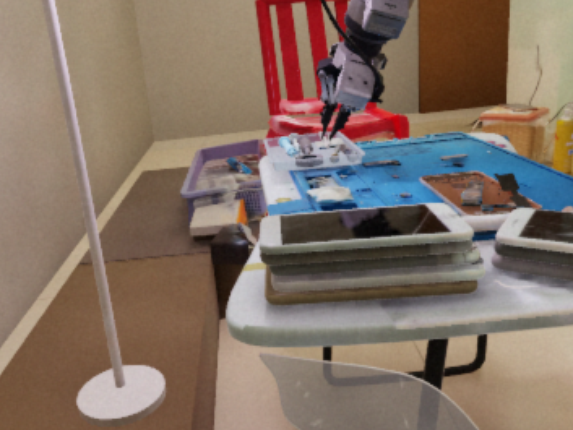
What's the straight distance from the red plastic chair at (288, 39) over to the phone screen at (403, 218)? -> 125 centimeters.
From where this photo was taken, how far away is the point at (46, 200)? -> 156 centimeters.
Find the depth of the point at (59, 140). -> 171 centimeters.
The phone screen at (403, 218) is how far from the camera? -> 45 centimeters.
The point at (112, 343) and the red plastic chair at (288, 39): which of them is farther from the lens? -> The red plastic chair at (288, 39).
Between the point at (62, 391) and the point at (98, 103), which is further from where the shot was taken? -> The point at (98, 103).
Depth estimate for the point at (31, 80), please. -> 153 centimeters.
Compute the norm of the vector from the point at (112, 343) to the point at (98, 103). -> 171 centimeters.
